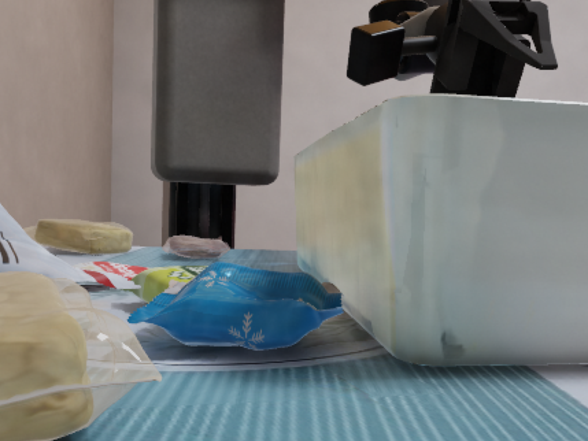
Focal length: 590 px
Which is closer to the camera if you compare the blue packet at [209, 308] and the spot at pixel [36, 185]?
The blue packet at [209, 308].
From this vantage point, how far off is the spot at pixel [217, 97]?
79.9 cm.
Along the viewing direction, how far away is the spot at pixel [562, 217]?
19.1 cm.
